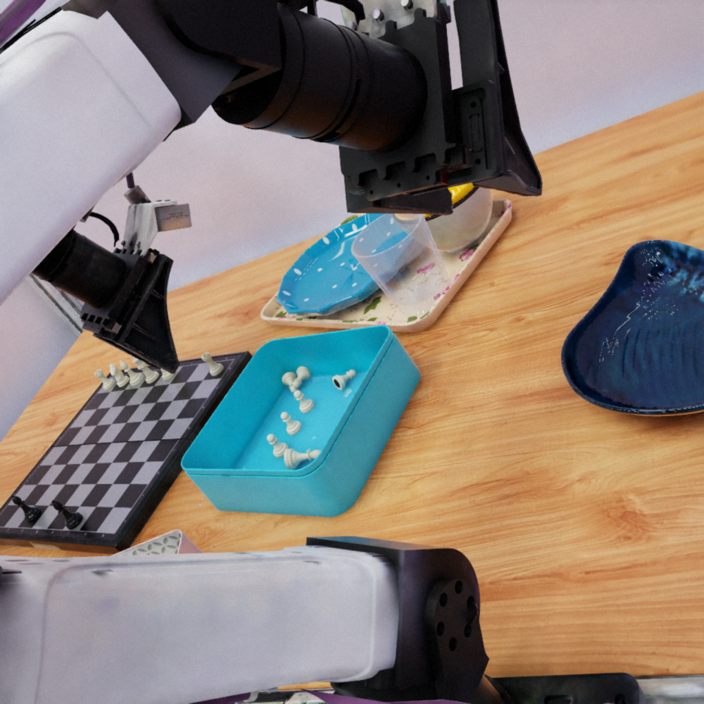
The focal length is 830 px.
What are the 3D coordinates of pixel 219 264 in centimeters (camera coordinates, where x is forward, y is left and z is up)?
(134.2, 21.5, 14.2)

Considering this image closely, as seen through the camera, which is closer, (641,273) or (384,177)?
(384,177)

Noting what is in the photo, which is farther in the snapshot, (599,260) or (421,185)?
(599,260)

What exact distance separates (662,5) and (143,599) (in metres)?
0.896

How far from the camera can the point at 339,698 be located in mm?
365

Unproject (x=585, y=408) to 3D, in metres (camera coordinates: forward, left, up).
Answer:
(0.654, -0.185, -0.045)

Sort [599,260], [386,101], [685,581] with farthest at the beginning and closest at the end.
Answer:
[599,260]
[685,581]
[386,101]

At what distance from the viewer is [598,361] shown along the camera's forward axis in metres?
0.674

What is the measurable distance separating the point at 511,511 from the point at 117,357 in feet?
2.636

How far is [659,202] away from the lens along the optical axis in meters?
0.816

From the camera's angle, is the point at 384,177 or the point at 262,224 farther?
the point at 262,224

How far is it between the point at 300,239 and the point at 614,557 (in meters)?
0.830

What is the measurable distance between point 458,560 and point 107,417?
742 millimetres

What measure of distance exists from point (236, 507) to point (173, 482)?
0.136 metres

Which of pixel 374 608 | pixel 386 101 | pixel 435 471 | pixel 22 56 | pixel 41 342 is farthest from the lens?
pixel 41 342

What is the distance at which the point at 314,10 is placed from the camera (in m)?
0.399

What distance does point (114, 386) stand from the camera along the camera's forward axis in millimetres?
1129

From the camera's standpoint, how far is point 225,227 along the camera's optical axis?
1.288 metres

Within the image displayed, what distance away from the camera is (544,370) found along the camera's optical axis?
0.715 metres

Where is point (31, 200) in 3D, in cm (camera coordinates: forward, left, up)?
(27.1, 10.5, 5.0)

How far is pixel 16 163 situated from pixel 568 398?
50.6 centimetres

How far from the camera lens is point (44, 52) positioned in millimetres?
275

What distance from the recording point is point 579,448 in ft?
2.053
